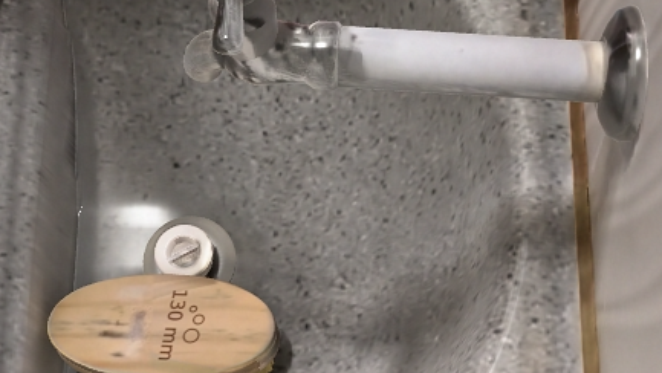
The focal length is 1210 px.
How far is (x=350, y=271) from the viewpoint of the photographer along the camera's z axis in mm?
719

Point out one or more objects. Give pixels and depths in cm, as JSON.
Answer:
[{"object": "wooden scrub brush", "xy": [217, 332], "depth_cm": 68.6}, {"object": "white pipe", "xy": [369, 57], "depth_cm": 45.8}, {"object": "white sink plug", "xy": [182, 242], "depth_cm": 74.5}]

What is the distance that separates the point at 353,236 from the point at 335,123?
7.0cm

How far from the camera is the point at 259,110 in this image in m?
0.761

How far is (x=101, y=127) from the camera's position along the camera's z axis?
2.549 ft

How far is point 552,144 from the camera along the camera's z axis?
58.1cm

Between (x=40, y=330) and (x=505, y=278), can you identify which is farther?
(x=40, y=330)

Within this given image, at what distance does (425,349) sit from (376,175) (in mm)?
122

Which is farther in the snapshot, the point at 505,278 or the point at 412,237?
the point at 412,237

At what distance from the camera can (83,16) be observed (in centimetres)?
76.2

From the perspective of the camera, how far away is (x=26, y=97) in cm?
72.0

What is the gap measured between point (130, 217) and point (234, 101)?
9.9 centimetres

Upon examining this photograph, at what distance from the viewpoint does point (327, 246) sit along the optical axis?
28.85 inches

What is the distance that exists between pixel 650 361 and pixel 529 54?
12.3 cm

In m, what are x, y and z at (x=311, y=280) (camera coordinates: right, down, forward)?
(-0.012, 0.057, 0.732)

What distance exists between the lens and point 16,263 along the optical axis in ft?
2.257

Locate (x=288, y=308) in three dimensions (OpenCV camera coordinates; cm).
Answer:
(-2.6, 7.4, 73.2)

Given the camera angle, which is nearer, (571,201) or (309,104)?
(571,201)
